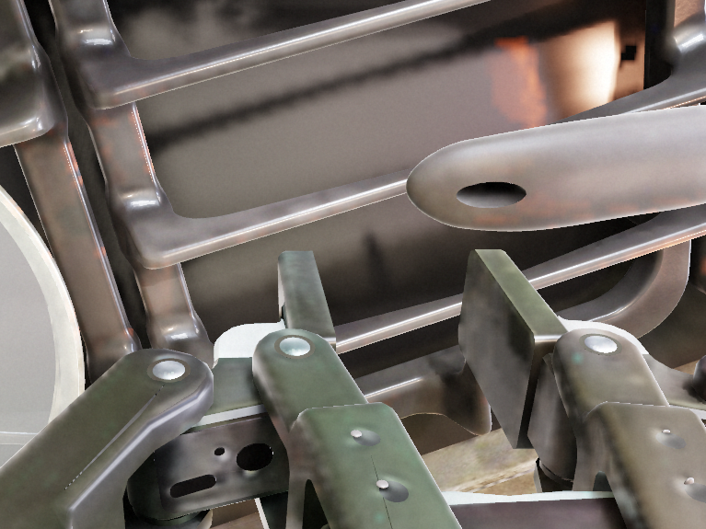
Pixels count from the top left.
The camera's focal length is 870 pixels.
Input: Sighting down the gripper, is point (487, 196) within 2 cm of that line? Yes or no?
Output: no
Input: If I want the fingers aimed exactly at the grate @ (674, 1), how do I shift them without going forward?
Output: right by 11.8 cm and up by 3.8 cm
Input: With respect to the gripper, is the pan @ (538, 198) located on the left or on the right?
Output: right
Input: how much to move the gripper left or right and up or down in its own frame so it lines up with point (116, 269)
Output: left by 7.0 cm and down by 5.2 cm
